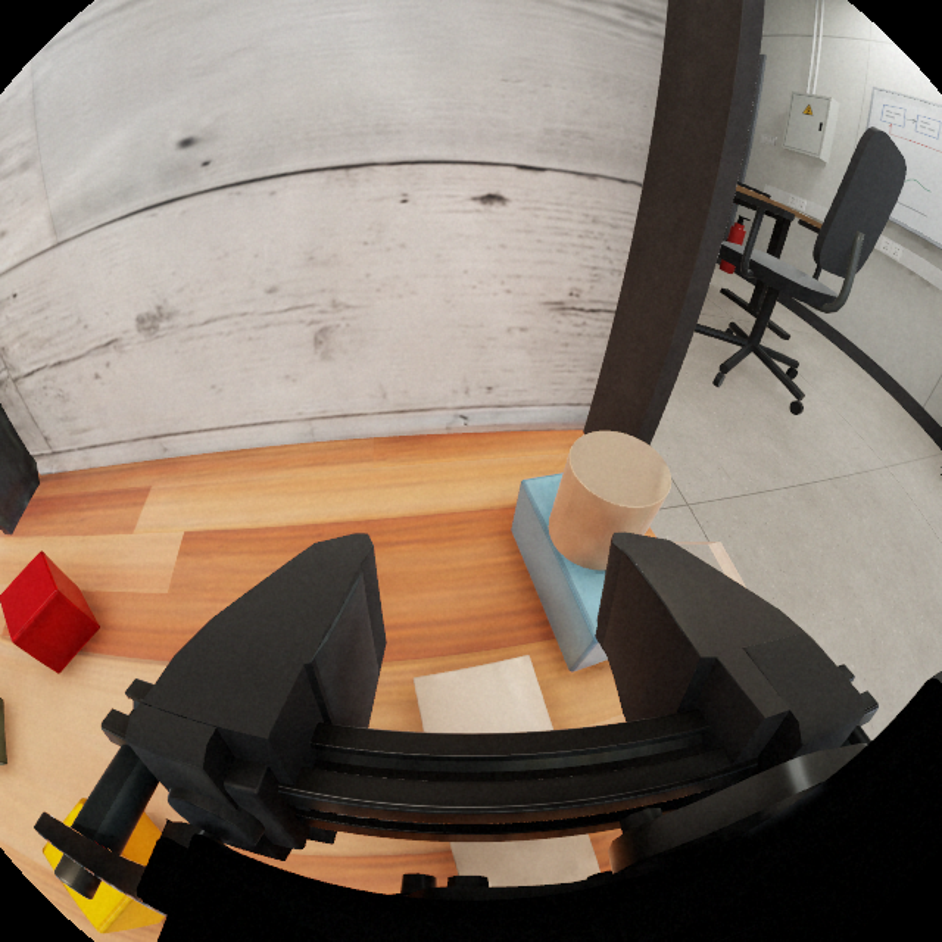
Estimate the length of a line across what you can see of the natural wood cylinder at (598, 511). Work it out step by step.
Real span ~ 3.9 cm
Endpoints: (574, 562), (635, 438)
Span in pixels = sqrt((635 - 574)**2 + (562 - 438)**2) = 138 px
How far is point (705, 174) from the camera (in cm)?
8.8
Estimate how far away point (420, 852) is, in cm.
7.8
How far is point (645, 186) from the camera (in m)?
0.12
